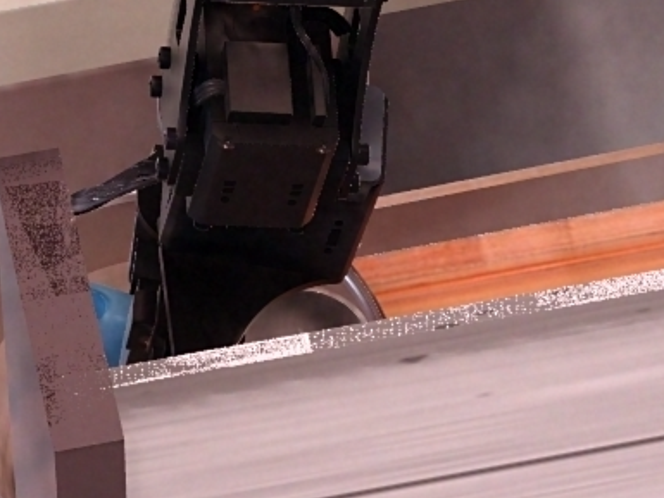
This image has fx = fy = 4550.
Find which of the point at (652, 57) and the point at (0, 417) lies farther from the camera. Tell me briefly. That's the point at (652, 57).
Estimate the distance from the camera to the point at (421, 95). Use cm. Tell me briefly. Approximately 169 cm.
How far do you reckon the point at (306, 281) is from the point at (6, 97) in cm? Tell me briefly. Around 43 cm.
What depth would a depth sensor at the camera report for the point at (306, 281) in cm? Tell me briefly. Depth: 110 cm.
Work out how far the point at (104, 138) is from the camera's viewpoint. Use cm. Tell me briefly. Depth: 155 cm.
In this picture, how far from the camera is the point at (497, 131) in cm? Tell me briefly. It's about 169 cm away.
how far away is the point at (6, 97) from the camera in this shot
Use cm. Tell me briefly. 152 cm from the camera.
